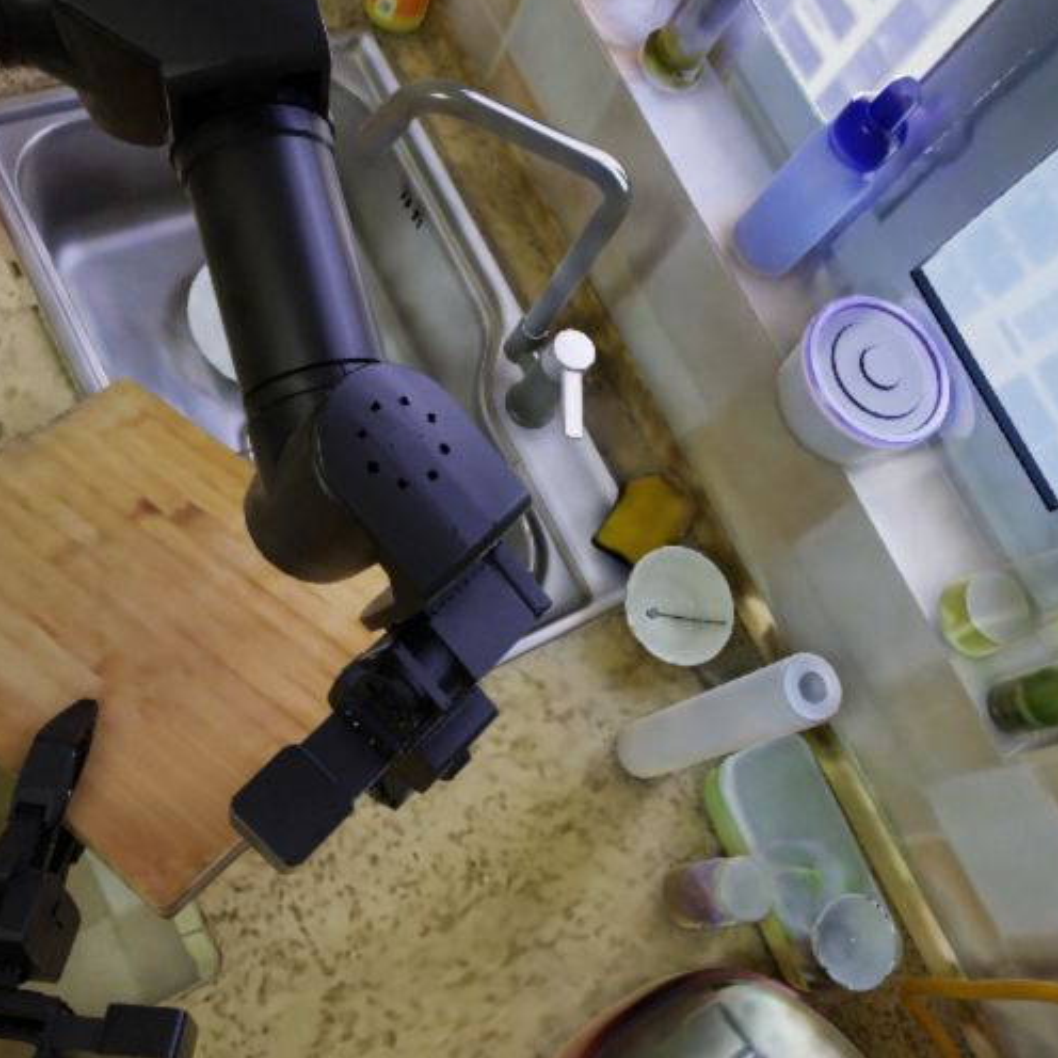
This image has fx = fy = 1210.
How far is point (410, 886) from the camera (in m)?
1.037
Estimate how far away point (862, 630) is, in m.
1.109
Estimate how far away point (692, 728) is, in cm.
99.9
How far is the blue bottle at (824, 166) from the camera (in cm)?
99.6
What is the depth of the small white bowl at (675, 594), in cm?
117.9
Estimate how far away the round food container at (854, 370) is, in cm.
101.7
